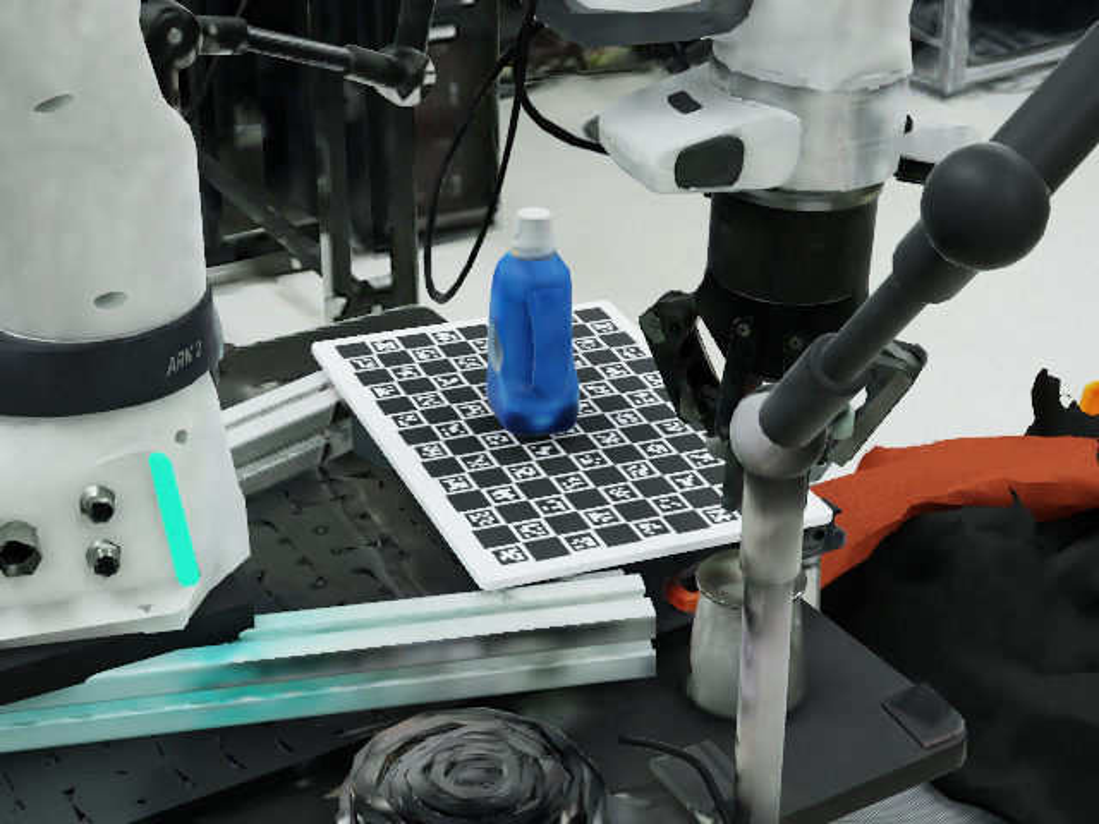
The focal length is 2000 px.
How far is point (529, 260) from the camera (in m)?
1.12
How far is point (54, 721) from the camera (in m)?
0.97
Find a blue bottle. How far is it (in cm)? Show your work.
Pixel: (517, 311)
Endpoints: (532, 260), (532, 435)
Size in the image = 435 - 260 = 175 px
True size ≈ 10.1 cm
Depth = focal length · true size / size in the image = 2000 · 10.1 / 175 = 115.4 cm
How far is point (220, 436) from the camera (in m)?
1.01
